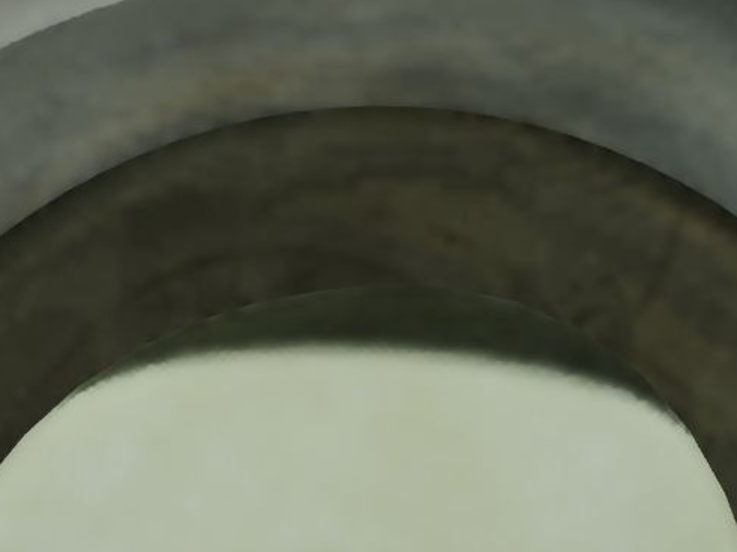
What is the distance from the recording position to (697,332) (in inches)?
6.66

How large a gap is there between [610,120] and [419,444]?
73mm

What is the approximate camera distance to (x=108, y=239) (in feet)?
0.551

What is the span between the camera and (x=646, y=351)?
0.170 meters

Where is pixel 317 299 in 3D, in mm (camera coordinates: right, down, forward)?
(-4, 2, 98)

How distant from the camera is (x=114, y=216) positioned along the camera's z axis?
16.7 centimetres

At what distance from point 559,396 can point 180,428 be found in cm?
3.2

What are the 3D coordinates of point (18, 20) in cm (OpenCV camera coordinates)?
(-3.4, -2.5, 11.2)

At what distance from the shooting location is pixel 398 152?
6.63 inches

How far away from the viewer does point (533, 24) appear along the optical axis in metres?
0.129

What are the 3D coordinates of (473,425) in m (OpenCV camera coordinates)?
(0.009, 0.012, 0.096)

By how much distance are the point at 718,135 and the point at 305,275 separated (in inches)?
2.45

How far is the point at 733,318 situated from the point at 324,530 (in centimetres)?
9.3

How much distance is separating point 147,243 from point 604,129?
0.067 m

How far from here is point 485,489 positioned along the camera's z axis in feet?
0.315

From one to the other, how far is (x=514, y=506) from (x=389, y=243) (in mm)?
79

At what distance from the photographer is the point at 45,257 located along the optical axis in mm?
167

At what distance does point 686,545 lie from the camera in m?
0.096
